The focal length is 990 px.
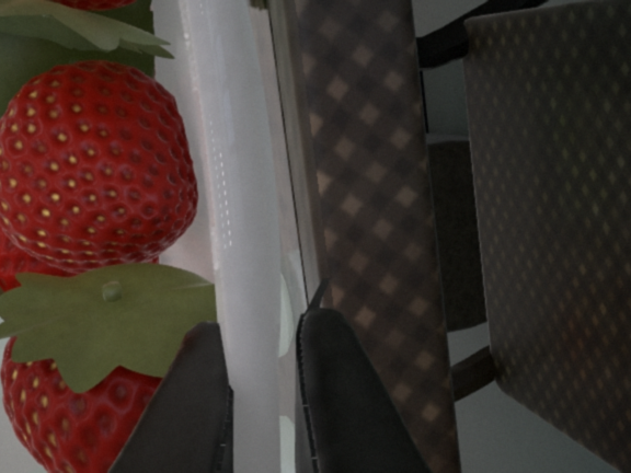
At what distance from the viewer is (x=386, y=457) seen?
70mm

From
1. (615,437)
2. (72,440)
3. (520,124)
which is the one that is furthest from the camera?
(520,124)

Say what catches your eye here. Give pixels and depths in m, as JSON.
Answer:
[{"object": "strawberry", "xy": [53, 173], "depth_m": 0.135}]

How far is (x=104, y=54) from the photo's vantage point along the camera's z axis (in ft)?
0.509

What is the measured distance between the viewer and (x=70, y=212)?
0.444 feet

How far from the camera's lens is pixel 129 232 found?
5.25 inches

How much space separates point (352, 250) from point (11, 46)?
0.375 m

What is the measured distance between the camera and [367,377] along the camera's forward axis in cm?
8.2

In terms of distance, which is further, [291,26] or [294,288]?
[294,288]

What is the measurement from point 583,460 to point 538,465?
197 mm

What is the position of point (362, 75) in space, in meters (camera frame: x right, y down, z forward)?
(0.024, -0.082, 0.504)

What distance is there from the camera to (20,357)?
0.114 metres

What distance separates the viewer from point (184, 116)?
5.68 inches

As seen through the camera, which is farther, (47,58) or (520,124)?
(520,124)

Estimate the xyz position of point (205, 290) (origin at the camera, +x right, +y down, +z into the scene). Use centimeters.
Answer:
(-1.4, 0.7, 12.4)

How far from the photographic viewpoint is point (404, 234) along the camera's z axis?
524 mm

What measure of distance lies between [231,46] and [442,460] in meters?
0.496

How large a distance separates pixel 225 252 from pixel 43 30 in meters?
0.082
